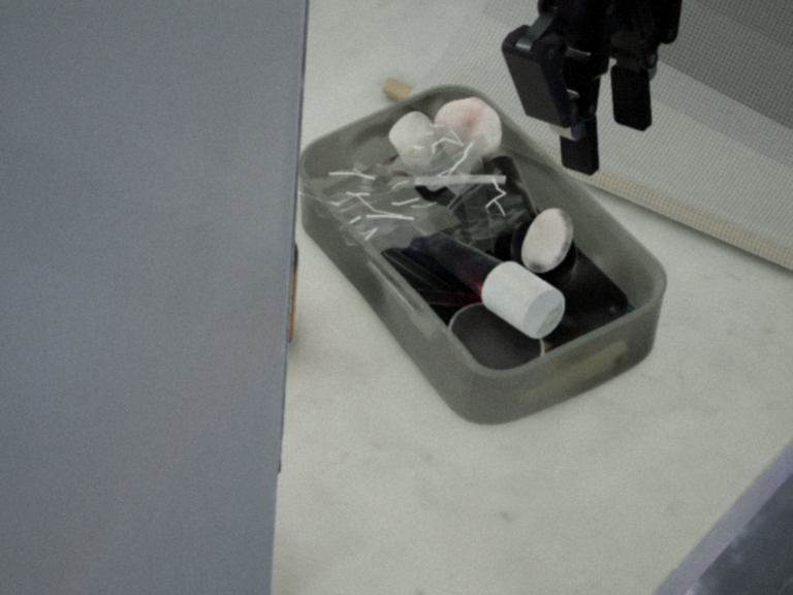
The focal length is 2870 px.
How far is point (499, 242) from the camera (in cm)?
174.2
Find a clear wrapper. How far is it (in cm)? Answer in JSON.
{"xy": [450, 162], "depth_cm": 174.4}
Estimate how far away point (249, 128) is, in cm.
72.5
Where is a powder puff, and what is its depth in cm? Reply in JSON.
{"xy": [541, 247], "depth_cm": 169.8}
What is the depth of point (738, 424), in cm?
167.2
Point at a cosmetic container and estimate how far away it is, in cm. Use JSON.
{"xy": [519, 308], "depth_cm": 163.7}
